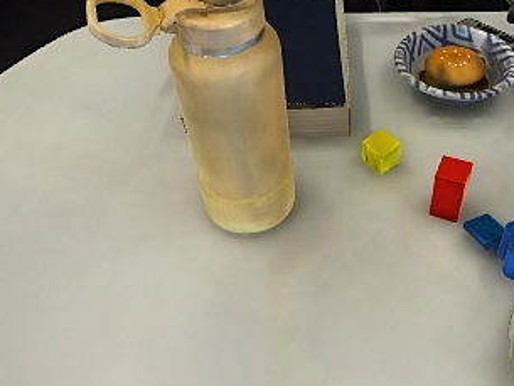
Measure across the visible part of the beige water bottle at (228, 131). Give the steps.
Actual size ≈ 8.6 cm
Edges: (188, 138), (287, 122)
Size in the image = √((287 - 188)² + (138 - 122)²) = 100 px
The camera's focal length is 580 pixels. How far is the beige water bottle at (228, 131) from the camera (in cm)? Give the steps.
Depth = focal length × actual size / size in the image = 580 × 8.6 / 100 = 49.9 cm
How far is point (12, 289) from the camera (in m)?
0.531
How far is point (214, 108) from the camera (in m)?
0.458
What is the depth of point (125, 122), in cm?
69.4
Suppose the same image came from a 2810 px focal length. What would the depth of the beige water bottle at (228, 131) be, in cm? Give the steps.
Depth = focal length × actual size / size in the image = 2810 × 8.6 / 100 = 241.7 cm
